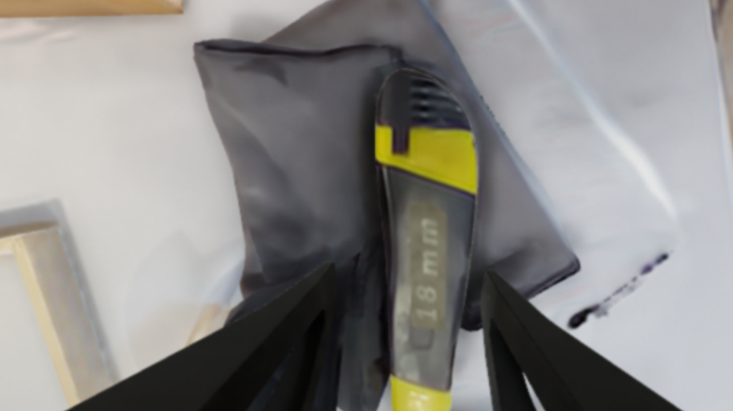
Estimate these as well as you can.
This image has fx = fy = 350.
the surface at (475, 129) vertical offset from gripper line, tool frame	up: 3.4 cm
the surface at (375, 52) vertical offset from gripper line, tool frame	up: 6.4 cm
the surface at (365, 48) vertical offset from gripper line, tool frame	up: 6.5 cm
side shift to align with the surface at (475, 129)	right: 2.5 cm
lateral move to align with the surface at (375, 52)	left: 1.6 cm
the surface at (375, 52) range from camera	13.6 cm
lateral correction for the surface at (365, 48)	left: 2.0 cm
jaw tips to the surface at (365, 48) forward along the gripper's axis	5.8 cm
